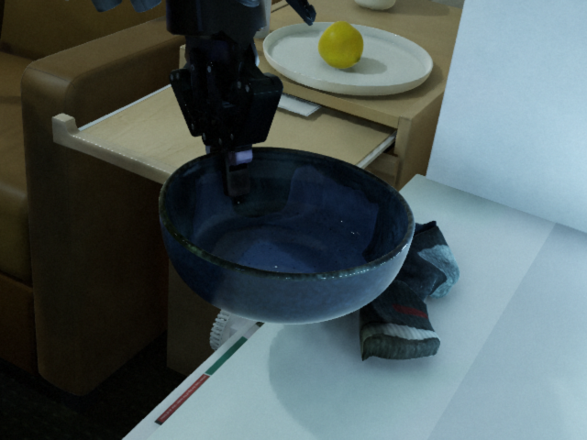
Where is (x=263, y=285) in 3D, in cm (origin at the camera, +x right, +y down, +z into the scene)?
(-1.9, 4.1, 53.2)

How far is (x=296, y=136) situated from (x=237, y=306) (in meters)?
0.641

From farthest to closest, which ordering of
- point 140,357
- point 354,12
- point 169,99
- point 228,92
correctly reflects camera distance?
point 140,357, point 354,12, point 169,99, point 228,92

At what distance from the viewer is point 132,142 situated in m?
1.107

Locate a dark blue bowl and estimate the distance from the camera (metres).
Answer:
[279,235], 0.673 metres

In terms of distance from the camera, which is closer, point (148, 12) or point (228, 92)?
point (228, 92)

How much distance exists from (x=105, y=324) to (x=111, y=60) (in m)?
0.495

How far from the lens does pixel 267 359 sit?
653 mm

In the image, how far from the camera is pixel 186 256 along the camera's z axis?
55.1 cm

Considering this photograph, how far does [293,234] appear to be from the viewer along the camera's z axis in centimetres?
67.7

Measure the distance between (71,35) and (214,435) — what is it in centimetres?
149.5

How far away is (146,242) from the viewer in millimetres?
1574

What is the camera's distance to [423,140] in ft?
4.098

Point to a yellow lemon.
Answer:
(341, 38)

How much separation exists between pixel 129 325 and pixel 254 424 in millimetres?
1071

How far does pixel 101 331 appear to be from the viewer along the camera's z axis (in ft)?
5.061

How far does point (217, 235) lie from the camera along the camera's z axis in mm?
653

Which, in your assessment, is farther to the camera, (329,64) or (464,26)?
(329,64)

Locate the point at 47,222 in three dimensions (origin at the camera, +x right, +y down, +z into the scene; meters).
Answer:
(-0.401, 0.004, 1.381)
